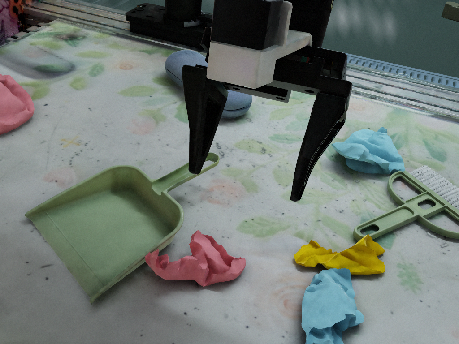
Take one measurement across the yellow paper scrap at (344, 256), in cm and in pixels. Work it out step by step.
True size ≈ 8.6 cm
Endpoints: (295, 260), (383, 253)
Size in the image = √((383 − 295)² + (260 − 253)²) = 88 px
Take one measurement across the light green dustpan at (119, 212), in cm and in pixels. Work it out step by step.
True size ≈ 15.2 cm
Endpoints: (59, 257), (186, 163)
Size in the image = √((186 − 59)² + (257 − 163)²) = 158 px
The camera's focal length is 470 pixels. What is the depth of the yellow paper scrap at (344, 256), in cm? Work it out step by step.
Distance = focal length × true size / size in the image = 470 × 8.6 / 88 = 45.9 cm
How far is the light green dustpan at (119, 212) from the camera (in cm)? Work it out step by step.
Distance = focal length × true size / size in the image = 470 × 15.2 / 158 = 45.2 cm
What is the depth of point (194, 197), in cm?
49.9
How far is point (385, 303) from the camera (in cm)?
40.8
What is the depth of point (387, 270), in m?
0.437
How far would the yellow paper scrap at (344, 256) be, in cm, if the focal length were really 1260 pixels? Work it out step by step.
Distance = focal length × true size / size in the image = 1260 × 8.6 / 88 = 123.1 cm
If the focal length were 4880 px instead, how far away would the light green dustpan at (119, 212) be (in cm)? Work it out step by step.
Distance = focal length × true size / size in the image = 4880 × 15.2 / 158 = 469.5 cm
